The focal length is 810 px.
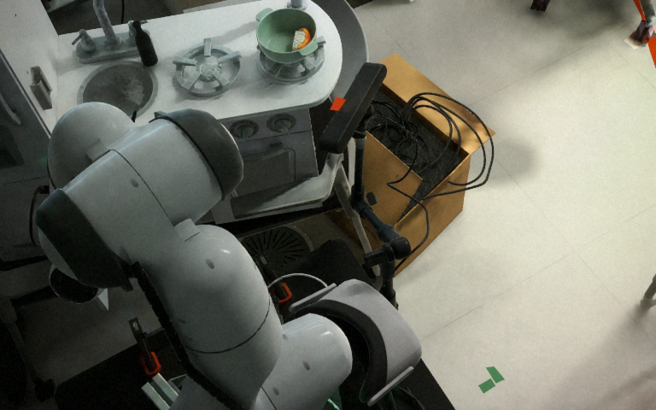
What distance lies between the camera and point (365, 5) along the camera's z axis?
9.611 feet

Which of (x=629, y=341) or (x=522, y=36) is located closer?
(x=629, y=341)

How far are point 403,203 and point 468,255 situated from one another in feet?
1.357

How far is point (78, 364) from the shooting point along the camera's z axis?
2.268m

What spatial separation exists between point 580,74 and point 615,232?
0.606 meters

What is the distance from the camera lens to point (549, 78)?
106.76 inches

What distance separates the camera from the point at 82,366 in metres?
2.264

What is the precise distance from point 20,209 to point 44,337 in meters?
0.715

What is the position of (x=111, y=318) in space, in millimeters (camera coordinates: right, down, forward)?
(-623, 325, 2336)

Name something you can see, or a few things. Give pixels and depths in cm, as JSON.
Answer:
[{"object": "black bottle", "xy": [147, 46], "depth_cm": 161.2}, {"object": "tap knob", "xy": [86, 42], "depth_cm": 164.9}, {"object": "green pot", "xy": [268, 33], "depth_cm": 162.5}, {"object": "tap spout", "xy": [98, 8], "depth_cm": 158.2}, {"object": "headset", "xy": [376, 326], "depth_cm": 129.3}]

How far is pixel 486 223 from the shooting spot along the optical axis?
2.435m

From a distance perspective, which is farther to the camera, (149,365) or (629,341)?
(629,341)

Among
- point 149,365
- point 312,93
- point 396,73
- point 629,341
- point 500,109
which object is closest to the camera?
point 149,365

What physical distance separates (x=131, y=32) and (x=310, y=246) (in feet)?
3.181

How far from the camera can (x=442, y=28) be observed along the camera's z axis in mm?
2852

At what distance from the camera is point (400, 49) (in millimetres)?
2813

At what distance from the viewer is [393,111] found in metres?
2.261

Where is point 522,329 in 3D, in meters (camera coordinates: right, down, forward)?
(0.539, 0.345, 2.254)
